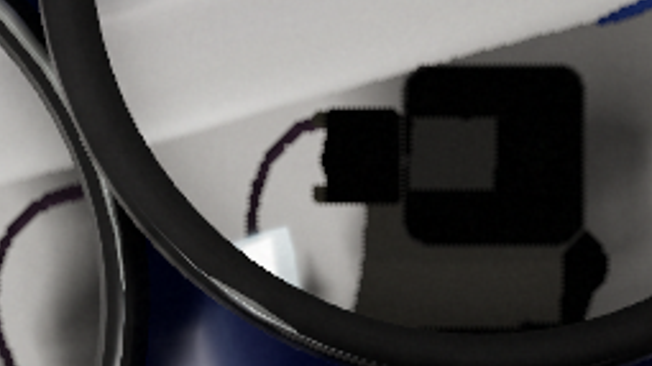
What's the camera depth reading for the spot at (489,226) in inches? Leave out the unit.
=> 3.7
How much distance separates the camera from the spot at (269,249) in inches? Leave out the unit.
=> 3.8
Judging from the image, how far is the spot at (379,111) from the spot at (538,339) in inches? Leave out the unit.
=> 1.0
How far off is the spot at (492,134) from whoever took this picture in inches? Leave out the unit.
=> 3.6
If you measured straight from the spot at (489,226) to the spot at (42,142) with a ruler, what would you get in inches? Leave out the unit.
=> 1.7
